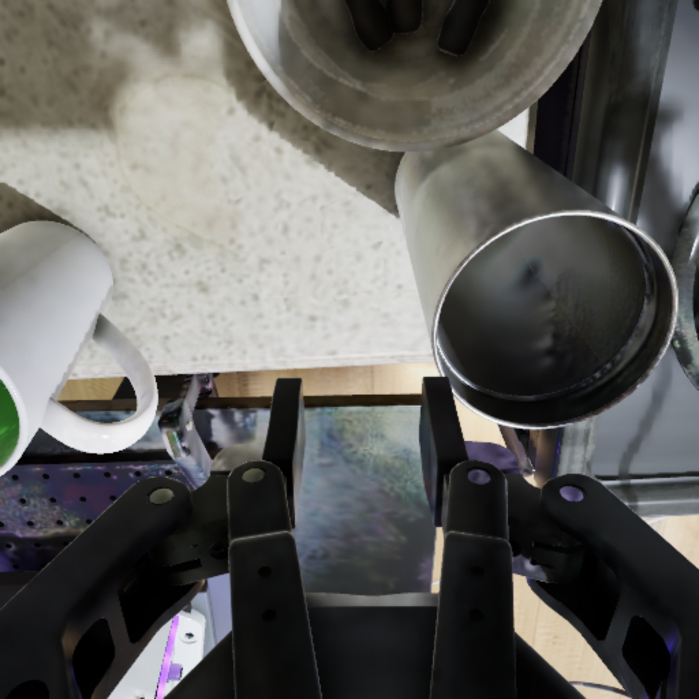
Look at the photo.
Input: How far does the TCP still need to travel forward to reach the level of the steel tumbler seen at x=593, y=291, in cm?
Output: 8.9cm or so.
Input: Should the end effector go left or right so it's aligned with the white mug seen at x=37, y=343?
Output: Left, no doubt.
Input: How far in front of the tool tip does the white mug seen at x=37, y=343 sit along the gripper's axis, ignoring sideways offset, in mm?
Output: Estimated 100mm.
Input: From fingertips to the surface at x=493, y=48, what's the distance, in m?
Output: Around 0.221m, I'd say.
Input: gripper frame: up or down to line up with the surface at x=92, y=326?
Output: In the gripper's own frame, pointing straight at the surface at x=92, y=326 requires the gripper to move down.
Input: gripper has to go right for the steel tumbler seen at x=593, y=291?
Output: yes
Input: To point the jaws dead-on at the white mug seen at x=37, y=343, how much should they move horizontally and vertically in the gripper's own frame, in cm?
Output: It's 14.3cm left and 3.4cm down in the gripper's frame.
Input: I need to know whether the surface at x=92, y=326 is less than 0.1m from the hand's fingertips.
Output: no
